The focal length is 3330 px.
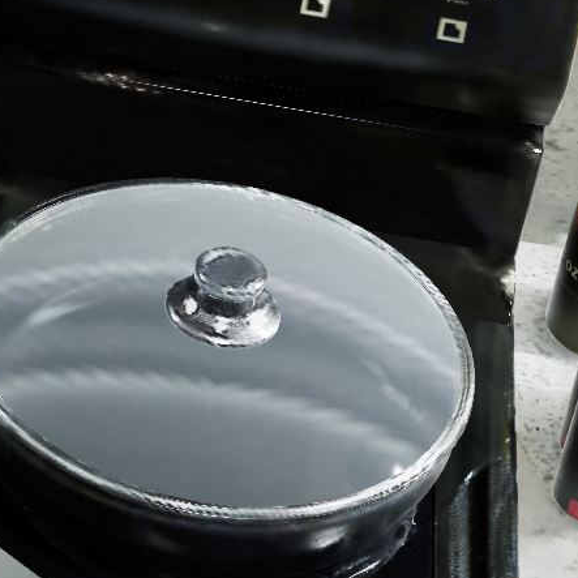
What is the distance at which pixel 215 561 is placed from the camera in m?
1.643

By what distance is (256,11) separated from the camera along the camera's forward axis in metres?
1.811

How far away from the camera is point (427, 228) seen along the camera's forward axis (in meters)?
1.910

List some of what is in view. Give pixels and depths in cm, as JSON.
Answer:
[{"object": "glass pan lid", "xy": [195, 312], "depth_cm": 169.5}]

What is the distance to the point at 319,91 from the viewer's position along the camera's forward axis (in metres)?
1.877

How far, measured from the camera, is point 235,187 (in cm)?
182.3

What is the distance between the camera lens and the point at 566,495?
184.8 centimetres

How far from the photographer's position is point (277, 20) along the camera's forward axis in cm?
181.3
